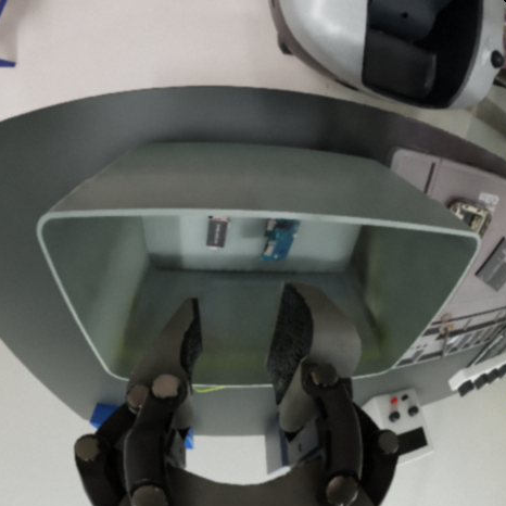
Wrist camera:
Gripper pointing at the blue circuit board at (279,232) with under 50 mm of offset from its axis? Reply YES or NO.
YES
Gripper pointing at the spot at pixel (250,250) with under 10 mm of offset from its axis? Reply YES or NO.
NO
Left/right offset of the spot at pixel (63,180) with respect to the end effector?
Left by 115 mm
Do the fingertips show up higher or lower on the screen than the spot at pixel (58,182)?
Lower
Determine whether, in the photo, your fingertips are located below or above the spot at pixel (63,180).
Below
